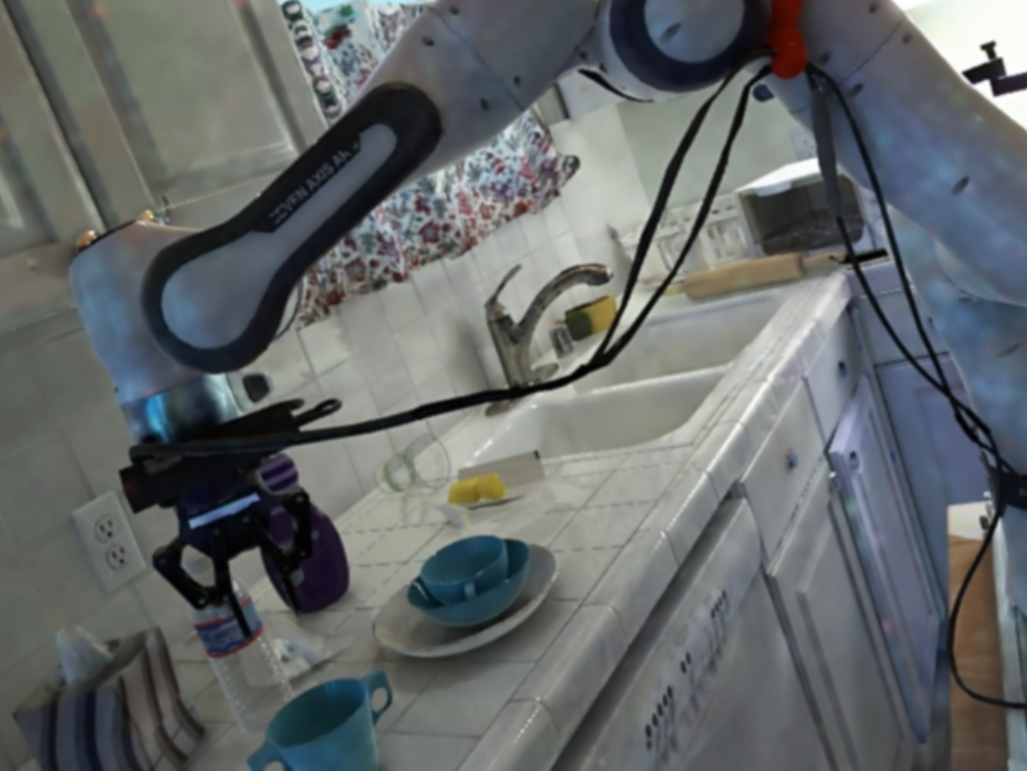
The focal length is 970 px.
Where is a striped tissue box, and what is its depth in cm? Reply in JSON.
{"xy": [114, 699], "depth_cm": 92.7}
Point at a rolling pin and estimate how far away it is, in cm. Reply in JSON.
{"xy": [749, 277], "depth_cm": 208.6}
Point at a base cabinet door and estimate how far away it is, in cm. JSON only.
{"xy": [891, 569], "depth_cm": 180.5}
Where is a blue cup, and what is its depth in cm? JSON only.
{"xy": [315, 725], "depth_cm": 89.1}
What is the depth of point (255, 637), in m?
0.990
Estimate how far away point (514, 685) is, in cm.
91.6
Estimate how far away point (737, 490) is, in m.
1.337
